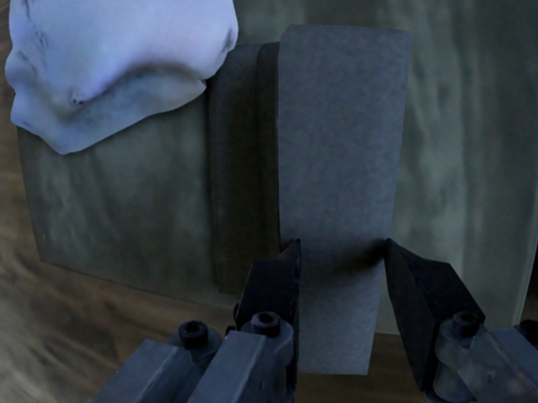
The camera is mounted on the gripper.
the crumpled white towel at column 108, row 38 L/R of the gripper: left
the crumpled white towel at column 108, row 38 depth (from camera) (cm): 14.5
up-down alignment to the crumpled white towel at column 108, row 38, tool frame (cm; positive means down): -8.5
